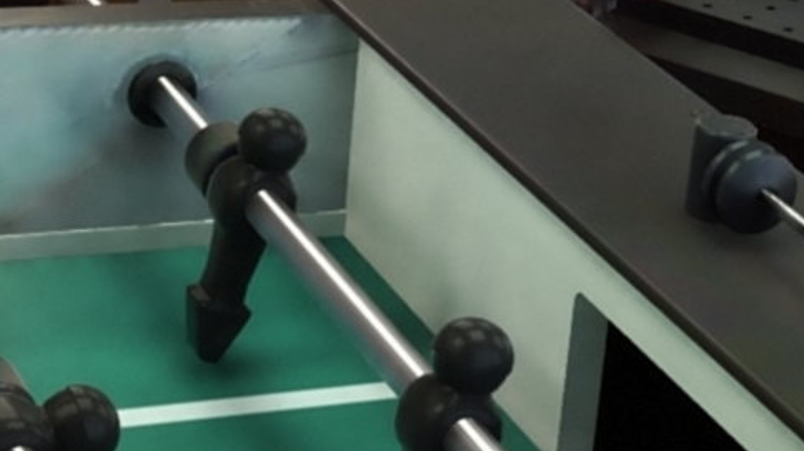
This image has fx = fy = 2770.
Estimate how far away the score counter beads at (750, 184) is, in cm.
102.7
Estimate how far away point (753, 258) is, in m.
1.014
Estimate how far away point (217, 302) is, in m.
1.118
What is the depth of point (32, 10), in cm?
120.0
